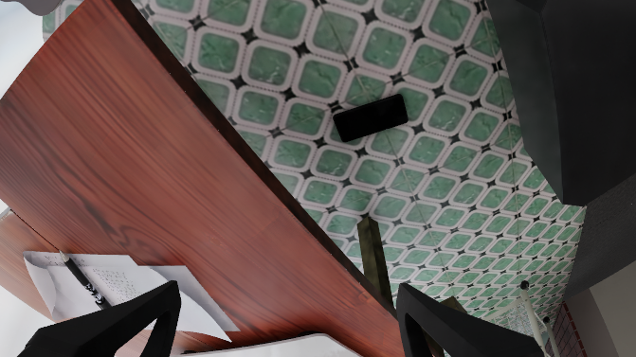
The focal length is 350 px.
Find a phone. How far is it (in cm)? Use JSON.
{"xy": [354, 122], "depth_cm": 78.8}
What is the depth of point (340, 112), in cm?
78.4
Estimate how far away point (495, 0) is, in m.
0.544
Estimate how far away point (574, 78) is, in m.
0.458
